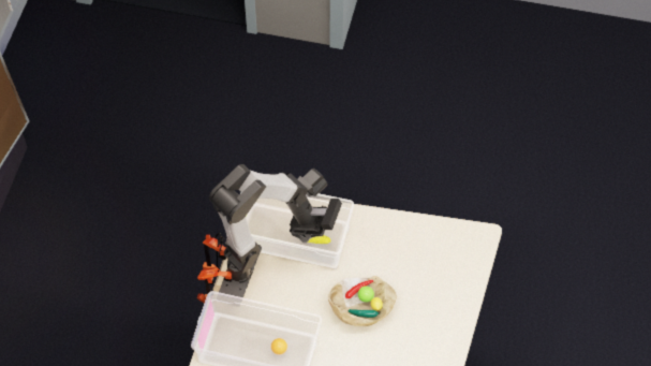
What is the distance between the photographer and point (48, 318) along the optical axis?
4.509 meters

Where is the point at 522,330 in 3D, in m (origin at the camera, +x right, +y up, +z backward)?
(0.655, -0.489, -4.486)

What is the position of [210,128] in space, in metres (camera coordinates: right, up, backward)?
(-0.423, 0.202, -4.940)

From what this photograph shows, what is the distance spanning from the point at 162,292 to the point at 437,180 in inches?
41.62

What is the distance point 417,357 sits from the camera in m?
3.626

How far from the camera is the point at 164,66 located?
5099mm

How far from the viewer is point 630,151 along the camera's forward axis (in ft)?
16.000

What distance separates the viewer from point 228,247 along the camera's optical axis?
142.12 inches

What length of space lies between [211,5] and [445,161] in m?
1.138

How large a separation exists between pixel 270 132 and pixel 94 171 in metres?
0.658

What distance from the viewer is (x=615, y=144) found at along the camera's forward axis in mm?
4895

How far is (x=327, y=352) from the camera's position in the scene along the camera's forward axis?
363.4 centimetres

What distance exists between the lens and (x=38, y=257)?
4640 mm

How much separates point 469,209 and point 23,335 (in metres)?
1.605

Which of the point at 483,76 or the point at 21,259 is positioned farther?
the point at 483,76

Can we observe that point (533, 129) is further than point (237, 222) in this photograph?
Yes

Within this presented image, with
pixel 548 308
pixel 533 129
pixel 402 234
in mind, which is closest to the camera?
pixel 402 234
